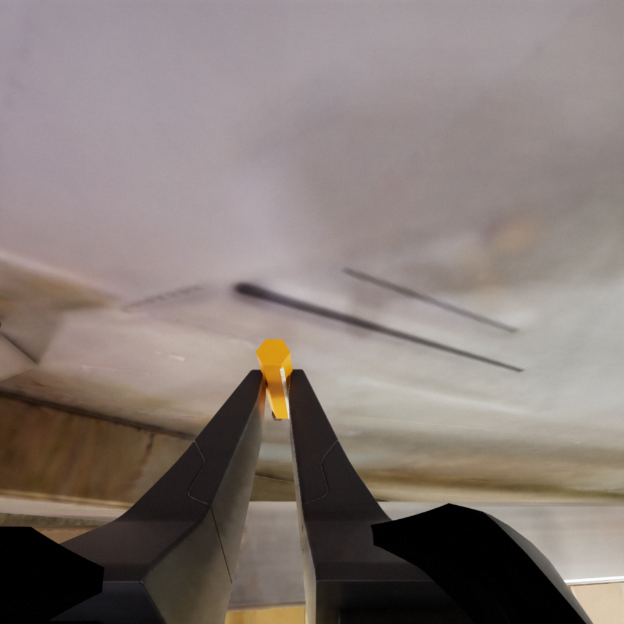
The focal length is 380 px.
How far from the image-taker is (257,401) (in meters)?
0.108

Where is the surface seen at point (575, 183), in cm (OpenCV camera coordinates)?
(7.3, -3.6, 10.5)

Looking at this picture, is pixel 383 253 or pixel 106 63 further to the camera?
pixel 383 253

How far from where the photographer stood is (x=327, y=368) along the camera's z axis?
0.612ft

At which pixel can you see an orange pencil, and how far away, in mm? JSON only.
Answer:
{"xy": [278, 380], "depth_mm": 116}

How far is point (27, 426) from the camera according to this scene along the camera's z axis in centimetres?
19.5

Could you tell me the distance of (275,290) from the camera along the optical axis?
0.138 metres

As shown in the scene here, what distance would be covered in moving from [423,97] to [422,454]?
28.4 centimetres

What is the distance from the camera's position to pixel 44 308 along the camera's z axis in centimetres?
14.2

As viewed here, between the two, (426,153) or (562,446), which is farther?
(562,446)

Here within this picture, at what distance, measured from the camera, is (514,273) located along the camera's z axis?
0.135 metres

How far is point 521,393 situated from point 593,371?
0.122 feet

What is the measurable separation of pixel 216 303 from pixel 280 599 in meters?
0.148

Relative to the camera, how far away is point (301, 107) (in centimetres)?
8.7

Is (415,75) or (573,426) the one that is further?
(573,426)

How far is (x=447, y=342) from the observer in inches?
6.73

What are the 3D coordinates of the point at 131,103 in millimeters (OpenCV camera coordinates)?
(-40, -46, 85)

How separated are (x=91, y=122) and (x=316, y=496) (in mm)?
97
